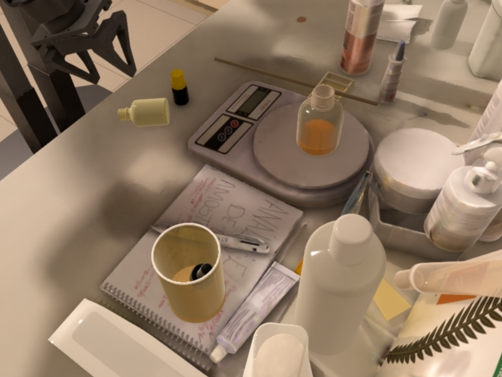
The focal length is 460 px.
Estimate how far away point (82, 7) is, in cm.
55.4
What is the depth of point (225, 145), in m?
0.640
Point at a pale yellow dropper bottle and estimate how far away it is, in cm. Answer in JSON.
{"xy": [155, 107], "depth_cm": 67.5}
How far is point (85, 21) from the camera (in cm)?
53.7
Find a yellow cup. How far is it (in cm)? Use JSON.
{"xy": [189, 297], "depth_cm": 44.8}
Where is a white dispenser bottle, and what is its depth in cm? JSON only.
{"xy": [457, 217], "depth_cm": 45.3}
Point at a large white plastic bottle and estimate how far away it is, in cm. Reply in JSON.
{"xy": [325, 294], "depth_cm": 37.2}
